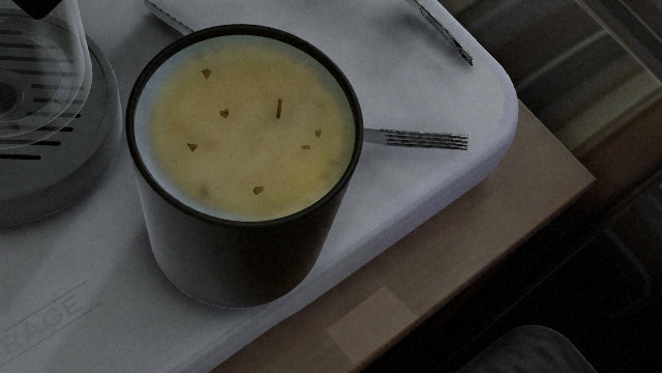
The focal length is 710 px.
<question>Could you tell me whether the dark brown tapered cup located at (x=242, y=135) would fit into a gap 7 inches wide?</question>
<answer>Yes.</answer>
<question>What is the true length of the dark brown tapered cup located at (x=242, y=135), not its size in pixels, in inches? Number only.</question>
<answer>5</answer>
